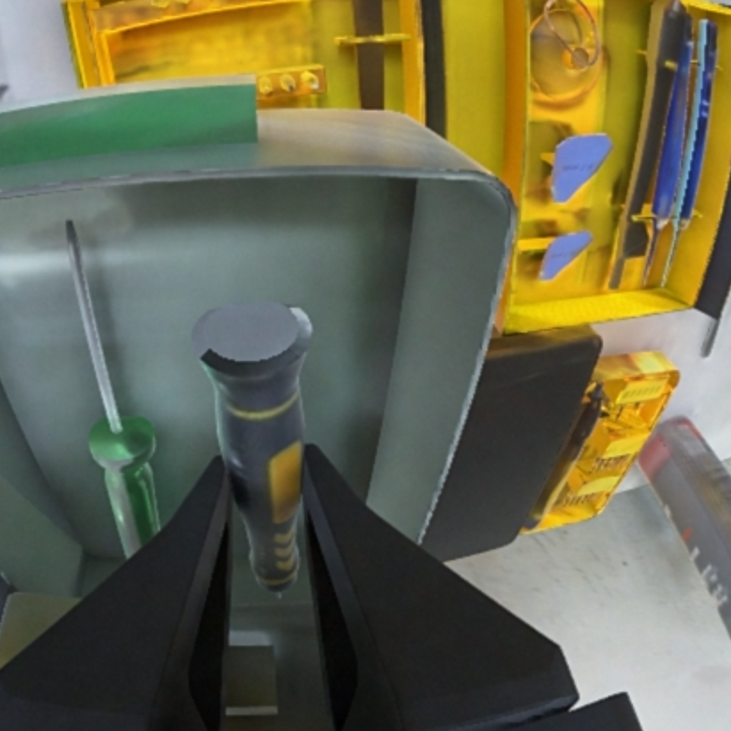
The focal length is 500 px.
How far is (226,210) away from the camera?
4.51 inches

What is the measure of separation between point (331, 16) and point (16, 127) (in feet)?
0.378

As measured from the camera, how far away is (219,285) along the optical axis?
0.127m

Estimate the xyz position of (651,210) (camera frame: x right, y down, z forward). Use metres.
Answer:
(0.133, -0.066, 0.196)

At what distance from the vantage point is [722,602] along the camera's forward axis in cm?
23.7

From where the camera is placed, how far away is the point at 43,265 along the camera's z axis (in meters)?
0.111

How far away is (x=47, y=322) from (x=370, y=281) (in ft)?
0.306

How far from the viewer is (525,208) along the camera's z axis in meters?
0.196

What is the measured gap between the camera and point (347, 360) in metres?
0.151

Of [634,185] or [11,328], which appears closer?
[11,328]

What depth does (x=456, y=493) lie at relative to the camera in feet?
0.834

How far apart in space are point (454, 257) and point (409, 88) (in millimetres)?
85

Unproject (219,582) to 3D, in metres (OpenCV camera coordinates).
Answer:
(-0.028, 0.045, 0.094)

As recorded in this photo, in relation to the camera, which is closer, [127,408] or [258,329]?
[258,329]

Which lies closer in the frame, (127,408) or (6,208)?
(6,208)

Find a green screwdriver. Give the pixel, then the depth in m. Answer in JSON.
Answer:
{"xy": [128, 472], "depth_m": 0.141}

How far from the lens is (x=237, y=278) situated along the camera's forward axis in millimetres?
127

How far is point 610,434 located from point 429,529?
124 millimetres
